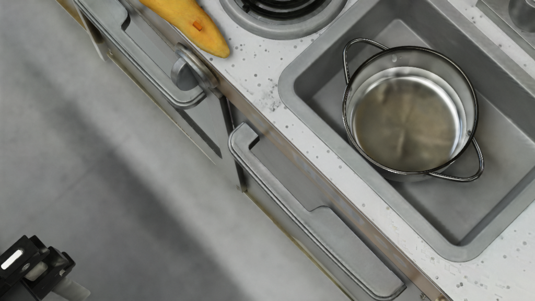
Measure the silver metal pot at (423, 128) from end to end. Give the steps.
True size: about 13.2 cm
Opposite edges: (342, 110), (479, 110)
Size in the image = 479 - 342 = 137 px
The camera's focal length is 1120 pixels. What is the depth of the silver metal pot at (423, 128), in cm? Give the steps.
Depth = focal length * true size / size in the image = 1120 * 13.2 / 137 = 107.9 cm
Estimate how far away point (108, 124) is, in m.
1.668
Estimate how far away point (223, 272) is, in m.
1.602
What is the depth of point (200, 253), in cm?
161.1
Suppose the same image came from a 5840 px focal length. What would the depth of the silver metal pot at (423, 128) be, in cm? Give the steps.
Depth = focal length * true size / size in the image = 5840 * 13.2 / 137 = 562.7 cm
